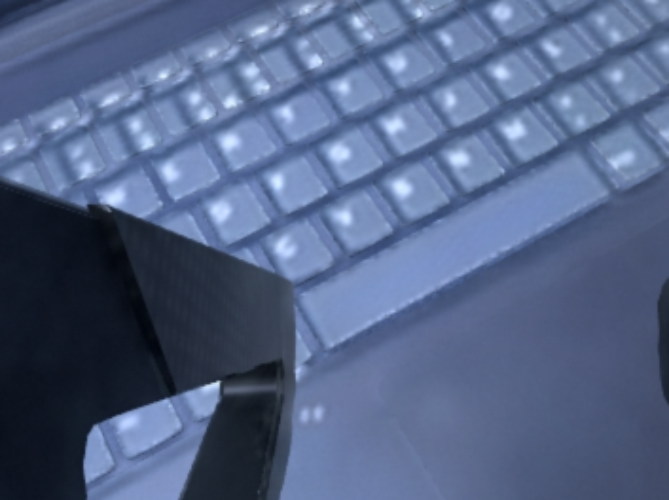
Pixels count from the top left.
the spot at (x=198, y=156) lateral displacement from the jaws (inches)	2.5 left
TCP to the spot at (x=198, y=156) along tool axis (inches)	4.6
